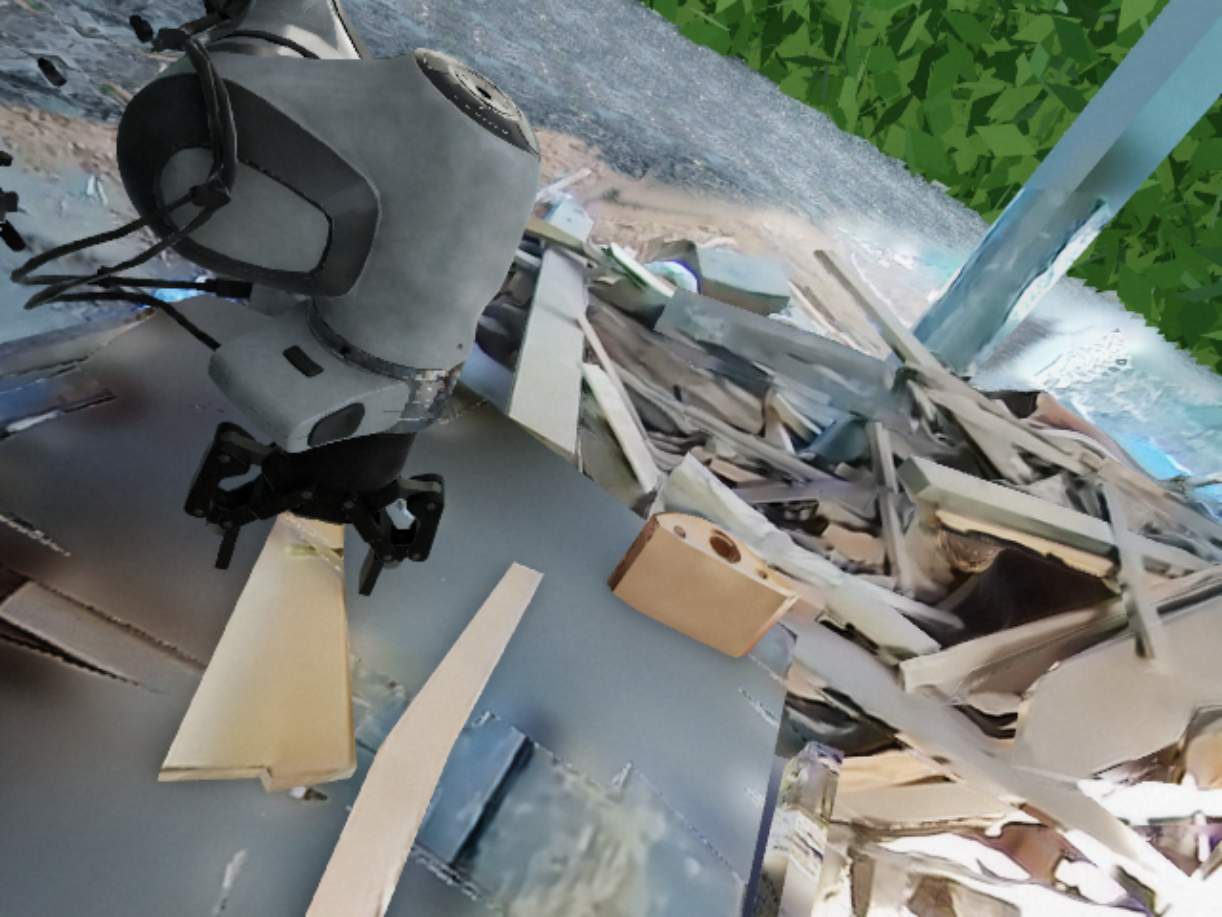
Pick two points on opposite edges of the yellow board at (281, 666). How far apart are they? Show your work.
Physical size ≈ 8.8 cm
Opposite edges: (221, 638), (351, 698)
Apparent size = sqrt((351 - 221)^2 + (698 - 638)^2) = 143 px
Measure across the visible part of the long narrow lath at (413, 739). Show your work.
Physical size ≈ 3.9 cm
Opposite edges: (392, 729), (448, 756)
Apparent size = sqrt((448 - 392)^2 + (756 - 729)^2) = 62 px
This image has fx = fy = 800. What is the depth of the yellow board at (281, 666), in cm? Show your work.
Depth = focal length * physical size / apparent size = 800 * 8.8 / 143 = 49.2 cm
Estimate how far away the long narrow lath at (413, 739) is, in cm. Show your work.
Depth = focal length * physical size / apparent size = 800 * 3.9 / 62 = 50.3 cm
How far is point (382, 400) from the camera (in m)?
0.413
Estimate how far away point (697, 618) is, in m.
0.709
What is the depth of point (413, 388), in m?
0.423
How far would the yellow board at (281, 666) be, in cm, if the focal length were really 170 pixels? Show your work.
Depth = focal length * physical size / apparent size = 170 * 8.8 / 143 = 10.5 cm
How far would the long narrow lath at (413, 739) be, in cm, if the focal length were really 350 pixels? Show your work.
Depth = focal length * physical size / apparent size = 350 * 3.9 / 62 = 22.0 cm
